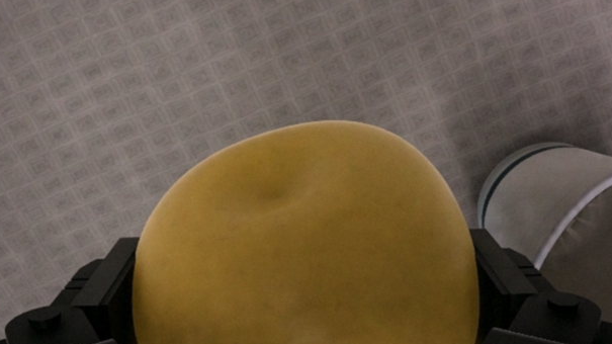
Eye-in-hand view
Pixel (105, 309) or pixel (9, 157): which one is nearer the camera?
pixel (105, 309)
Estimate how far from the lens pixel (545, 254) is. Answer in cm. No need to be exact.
17 cm
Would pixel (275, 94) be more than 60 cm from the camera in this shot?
nope
